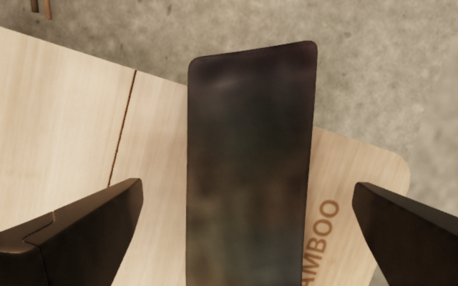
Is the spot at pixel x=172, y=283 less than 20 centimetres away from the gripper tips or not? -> yes
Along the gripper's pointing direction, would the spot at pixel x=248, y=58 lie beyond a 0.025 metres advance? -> no
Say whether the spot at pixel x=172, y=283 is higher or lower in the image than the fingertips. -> lower
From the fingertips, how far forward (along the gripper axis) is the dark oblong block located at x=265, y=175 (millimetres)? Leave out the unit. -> 7
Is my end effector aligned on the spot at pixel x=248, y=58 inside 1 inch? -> no
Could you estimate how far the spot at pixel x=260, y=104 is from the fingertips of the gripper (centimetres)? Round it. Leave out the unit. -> 3
